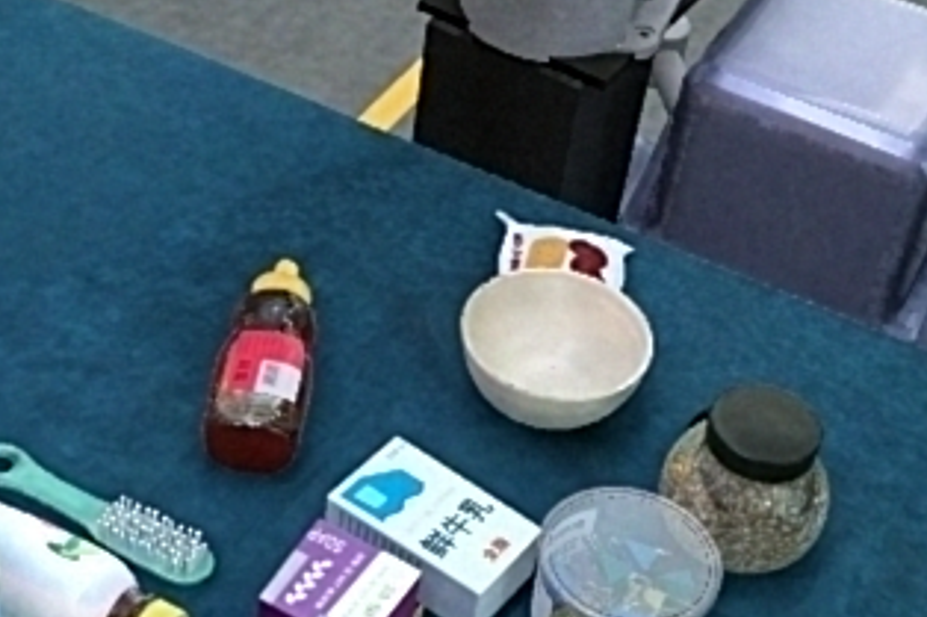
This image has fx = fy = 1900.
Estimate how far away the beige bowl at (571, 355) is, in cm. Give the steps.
Physical span ≈ 11.9 cm
Edge pixels: (464, 348), (652, 348)
Span in pixels = 652 - 464 = 188 px
Distance = focal length × physical span / span in pixels = 1900 × 11.9 / 188 = 120.3 cm
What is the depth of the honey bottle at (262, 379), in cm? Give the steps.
Physical span ≈ 6.1 cm
Edge pixels: (212, 369), (310, 389)
Span in pixels = √((310 - 212)² + (389 - 369)²) = 100 px
Distance = focal length × physical span / span in pixels = 1900 × 6.1 / 100 = 115.9 cm
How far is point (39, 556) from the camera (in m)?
1.02
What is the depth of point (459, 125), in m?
1.55
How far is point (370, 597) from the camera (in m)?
1.03
